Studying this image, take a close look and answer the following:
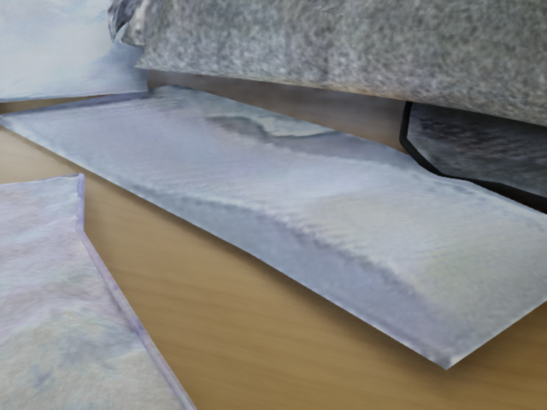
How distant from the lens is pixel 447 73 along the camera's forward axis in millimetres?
515

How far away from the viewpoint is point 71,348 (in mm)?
331

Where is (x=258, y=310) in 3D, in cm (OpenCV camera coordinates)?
(-0.5, 3.7, 42.6)

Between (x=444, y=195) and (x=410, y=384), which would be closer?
(x=410, y=384)

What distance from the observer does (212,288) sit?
1.440 ft

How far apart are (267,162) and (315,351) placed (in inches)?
5.24

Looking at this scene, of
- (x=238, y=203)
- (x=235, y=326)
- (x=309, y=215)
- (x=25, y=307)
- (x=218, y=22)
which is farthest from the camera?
(x=218, y=22)

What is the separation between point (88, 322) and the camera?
0.34 meters

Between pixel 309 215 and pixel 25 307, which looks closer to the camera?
pixel 25 307

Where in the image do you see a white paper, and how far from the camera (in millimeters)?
(391, 221), 440 millimeters

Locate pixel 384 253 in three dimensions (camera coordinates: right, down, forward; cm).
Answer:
(3.8, 1.7, 42.4)

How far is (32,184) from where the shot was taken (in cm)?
49.1

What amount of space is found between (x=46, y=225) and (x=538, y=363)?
0.566 ft

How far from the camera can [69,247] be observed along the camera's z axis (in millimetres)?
402

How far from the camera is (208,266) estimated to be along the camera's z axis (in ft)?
1.49

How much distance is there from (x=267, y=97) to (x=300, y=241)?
0.17 metres

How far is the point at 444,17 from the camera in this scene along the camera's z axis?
1.692 feet

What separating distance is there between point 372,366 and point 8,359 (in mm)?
125
